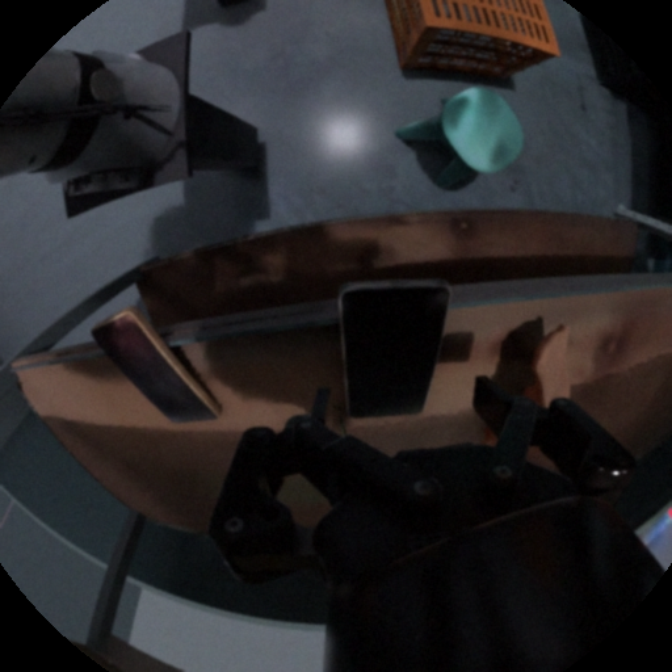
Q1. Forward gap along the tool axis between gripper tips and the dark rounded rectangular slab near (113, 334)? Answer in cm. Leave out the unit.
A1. 2.0

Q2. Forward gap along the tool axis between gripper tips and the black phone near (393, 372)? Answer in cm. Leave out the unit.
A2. 4.9

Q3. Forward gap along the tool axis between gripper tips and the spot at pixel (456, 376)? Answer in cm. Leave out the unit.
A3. 7.6

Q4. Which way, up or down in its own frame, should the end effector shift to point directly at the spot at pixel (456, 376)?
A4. down

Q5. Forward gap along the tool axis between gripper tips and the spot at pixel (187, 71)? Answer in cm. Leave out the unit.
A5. 8.2

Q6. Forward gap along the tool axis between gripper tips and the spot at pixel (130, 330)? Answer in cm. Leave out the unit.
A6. 1.9

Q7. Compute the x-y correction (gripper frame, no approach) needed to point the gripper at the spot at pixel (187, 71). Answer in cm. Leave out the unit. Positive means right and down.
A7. (-21.0, -31.4)

